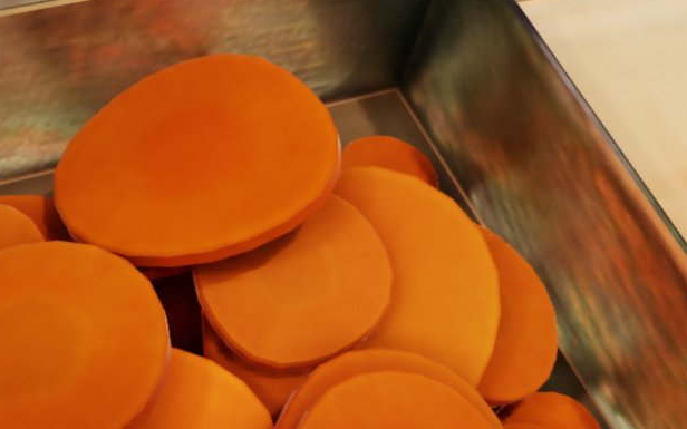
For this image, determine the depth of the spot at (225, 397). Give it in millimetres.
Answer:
246 millimeters
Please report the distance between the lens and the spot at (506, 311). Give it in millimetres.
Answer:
278 millimeters
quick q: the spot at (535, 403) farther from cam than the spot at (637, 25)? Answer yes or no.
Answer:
No
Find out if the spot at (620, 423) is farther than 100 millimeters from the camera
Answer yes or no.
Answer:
Yes
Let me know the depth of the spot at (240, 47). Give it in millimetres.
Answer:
296 millimeters
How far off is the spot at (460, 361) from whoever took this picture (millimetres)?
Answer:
262 millimeters
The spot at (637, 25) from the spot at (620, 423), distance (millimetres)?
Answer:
105 millimeters
